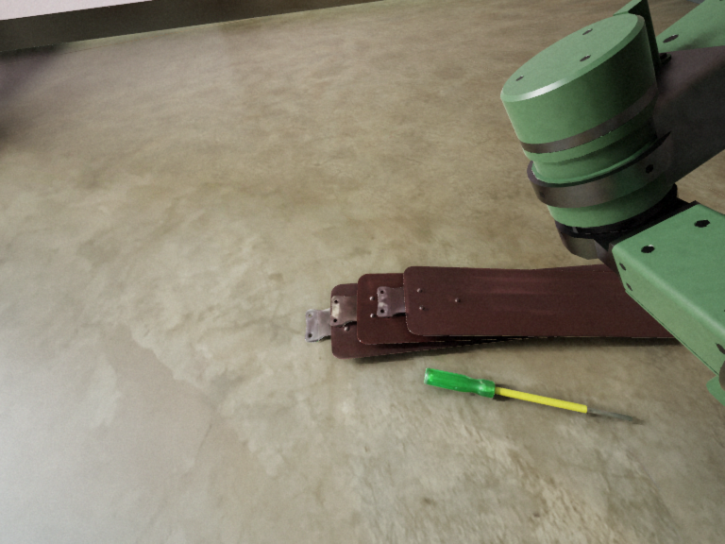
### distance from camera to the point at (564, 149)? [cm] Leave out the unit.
17.2

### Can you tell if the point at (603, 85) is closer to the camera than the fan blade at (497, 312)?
yep

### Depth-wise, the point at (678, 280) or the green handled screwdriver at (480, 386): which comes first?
point at (678, 280)

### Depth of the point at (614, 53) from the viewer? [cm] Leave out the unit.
14.3

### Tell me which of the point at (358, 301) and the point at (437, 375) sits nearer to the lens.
point at (437, 375)

